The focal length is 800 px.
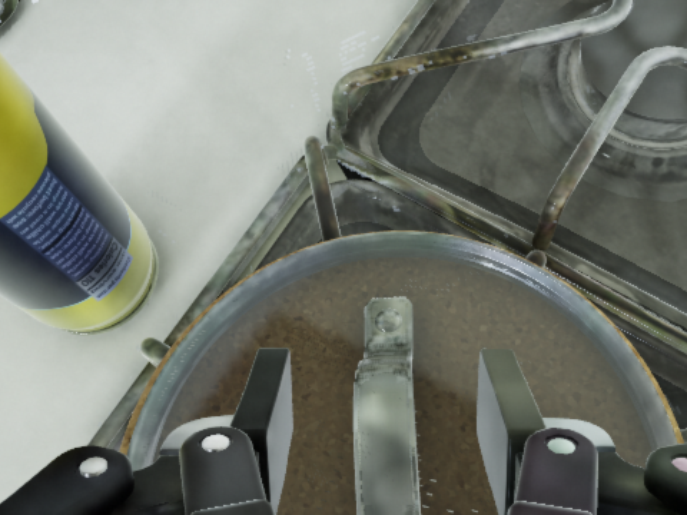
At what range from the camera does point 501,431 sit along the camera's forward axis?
0.474 feet

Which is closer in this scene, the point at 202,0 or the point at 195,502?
the point at 195,502

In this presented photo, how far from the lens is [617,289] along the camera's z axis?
1.004ft

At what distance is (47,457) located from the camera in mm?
312

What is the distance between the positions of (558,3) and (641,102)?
0.275ft

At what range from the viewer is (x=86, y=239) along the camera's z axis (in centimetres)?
27.2

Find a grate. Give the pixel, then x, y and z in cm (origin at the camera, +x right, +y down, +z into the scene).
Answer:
[309, 162], at (-1.3, -3.6, 30.4)

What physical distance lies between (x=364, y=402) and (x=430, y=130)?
0.612 feet

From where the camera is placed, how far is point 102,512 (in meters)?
0.121

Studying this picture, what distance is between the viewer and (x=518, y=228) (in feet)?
1.056

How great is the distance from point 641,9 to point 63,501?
324 millimetres

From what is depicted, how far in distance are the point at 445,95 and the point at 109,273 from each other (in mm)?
175

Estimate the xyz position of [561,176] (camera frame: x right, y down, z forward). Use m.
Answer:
(0.080, -0.030, 0.290)

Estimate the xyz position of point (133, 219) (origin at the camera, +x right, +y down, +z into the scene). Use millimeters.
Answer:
(-81, -15, 311)

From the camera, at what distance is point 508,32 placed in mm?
383

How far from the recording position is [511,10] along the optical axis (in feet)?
1.271

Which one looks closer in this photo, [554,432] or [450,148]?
[554,432]

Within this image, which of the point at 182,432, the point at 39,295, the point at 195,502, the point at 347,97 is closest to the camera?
the point at 195,502
